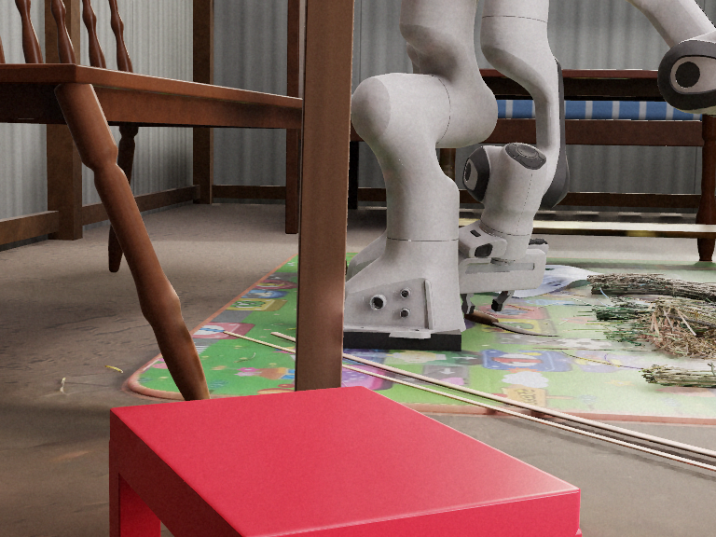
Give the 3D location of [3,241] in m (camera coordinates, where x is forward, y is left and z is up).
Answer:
(2.900, 0.933, 0.070)

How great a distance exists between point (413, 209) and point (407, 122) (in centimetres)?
13.3

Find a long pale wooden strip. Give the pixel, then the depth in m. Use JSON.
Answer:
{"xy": [547, 423], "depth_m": 1.235}

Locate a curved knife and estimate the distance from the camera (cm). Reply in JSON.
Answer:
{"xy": [475, 317], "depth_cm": 190.4}

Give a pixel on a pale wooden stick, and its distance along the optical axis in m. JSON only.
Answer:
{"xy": [589, 423], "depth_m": 1.238}

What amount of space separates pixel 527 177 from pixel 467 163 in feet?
0.504

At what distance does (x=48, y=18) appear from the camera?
10.631ft

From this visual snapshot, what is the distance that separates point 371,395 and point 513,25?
1.141m

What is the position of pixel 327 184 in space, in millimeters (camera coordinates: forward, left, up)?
(1122, 31, 85)

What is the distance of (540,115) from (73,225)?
1821 millimetres

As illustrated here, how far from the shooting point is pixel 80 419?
1.250 metres

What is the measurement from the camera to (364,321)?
1.677m

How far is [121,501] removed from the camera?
0.761 m

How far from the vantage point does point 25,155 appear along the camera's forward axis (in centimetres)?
312.6

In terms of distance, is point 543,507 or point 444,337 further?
point 444,337

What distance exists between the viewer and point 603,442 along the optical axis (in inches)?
47.21

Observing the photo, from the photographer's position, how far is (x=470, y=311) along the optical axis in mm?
1899

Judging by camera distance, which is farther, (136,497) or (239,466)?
(136,497)

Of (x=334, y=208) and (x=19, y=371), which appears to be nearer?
(x=334, y=208)

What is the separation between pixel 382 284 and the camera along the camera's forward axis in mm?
1665
